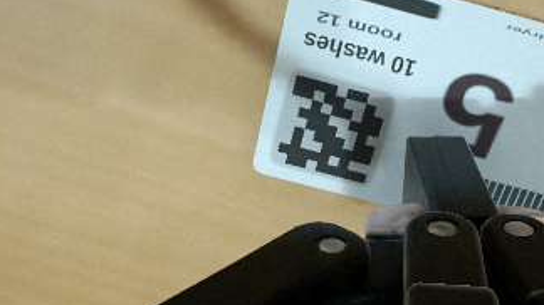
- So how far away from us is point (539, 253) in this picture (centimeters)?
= 12.2
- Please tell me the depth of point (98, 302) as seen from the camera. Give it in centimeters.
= 21.4
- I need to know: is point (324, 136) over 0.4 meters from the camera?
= No.
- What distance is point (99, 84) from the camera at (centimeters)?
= 18.8
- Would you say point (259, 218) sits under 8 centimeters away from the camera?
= No.
